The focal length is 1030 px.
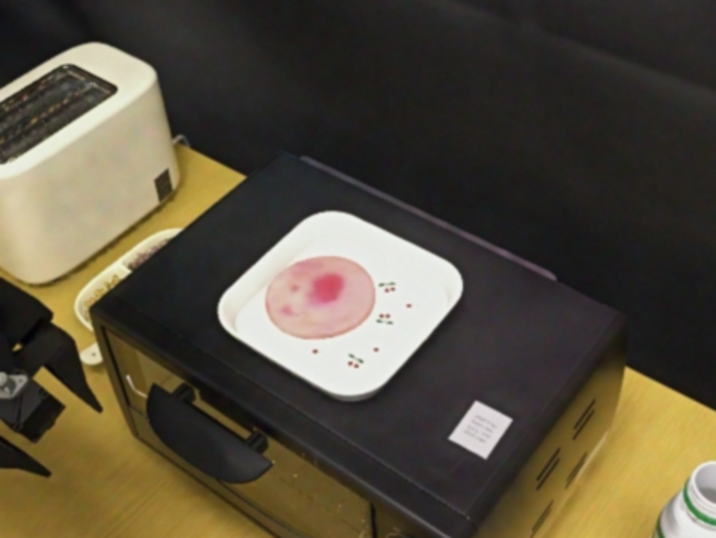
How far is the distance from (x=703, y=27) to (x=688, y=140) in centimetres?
12.5

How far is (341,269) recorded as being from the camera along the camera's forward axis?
31.31 inches

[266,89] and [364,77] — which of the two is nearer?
[364,77]

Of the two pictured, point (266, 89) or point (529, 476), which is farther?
point (266, 89)

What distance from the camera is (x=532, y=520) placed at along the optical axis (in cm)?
75.1

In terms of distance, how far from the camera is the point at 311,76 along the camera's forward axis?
1.16 metres

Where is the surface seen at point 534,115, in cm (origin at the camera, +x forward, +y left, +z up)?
(102.0, -17.5, 15.3)

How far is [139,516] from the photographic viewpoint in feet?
2.90

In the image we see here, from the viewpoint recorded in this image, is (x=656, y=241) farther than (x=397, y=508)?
Yes

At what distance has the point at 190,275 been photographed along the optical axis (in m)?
0.81

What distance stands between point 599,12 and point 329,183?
27.6 cm

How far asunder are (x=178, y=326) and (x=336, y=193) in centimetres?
18.4

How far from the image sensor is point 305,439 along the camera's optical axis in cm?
69.7

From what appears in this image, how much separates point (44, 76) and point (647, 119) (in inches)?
24.14

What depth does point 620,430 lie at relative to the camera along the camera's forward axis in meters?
0.93

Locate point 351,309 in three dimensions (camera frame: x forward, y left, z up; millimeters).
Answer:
(766, 5, -30)

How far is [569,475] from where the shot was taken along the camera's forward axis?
0.79 m
